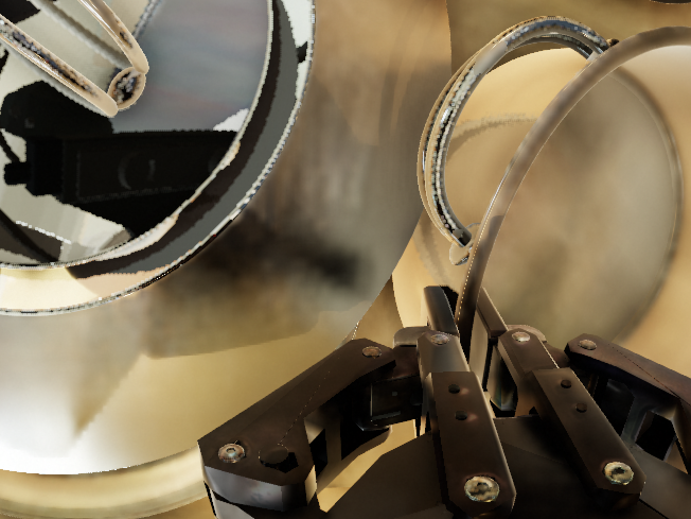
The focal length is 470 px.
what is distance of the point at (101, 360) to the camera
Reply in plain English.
Depth: 12.1 cm.
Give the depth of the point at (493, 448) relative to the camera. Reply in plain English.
The point at (493, 448) sits about 7.7 cm away.
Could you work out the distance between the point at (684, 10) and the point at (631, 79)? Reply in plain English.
Estimated: 8.2 cm.
